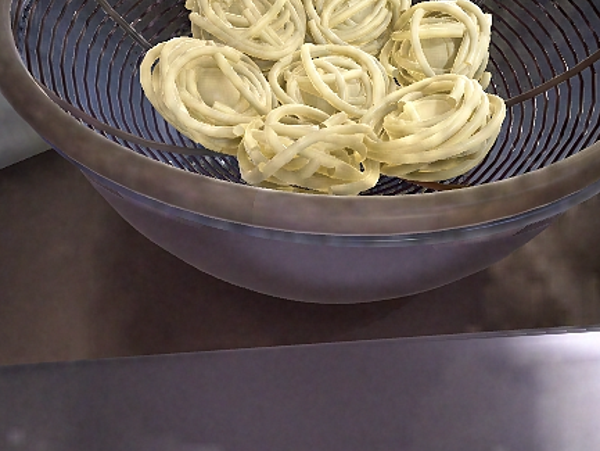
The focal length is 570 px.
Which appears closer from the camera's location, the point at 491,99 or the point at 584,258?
the point at 491,99

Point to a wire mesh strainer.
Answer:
(236, 208)

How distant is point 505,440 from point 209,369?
6.4 centimetres

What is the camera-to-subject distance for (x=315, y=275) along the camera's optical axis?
123mm

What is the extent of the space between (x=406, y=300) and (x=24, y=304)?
12.1cm

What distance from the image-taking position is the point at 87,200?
0.686 ft

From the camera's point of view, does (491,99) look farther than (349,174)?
Yes

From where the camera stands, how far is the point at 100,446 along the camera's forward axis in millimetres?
112

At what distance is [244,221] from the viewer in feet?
0.32

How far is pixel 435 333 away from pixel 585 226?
76 millimetres

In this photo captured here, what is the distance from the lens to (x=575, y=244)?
0.20 metres

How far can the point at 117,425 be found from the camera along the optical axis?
11.7 cm

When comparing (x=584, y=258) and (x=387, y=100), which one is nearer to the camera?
(x=387, y=100)

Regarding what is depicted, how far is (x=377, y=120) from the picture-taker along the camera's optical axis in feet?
0.56

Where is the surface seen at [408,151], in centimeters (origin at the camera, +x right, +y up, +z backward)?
(2.8, 1.9, -14.8)

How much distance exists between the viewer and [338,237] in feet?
0.34

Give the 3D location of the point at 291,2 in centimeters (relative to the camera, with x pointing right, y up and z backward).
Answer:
(-0.3, 7.8, -19.7)

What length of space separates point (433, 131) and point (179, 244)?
2.77 inches
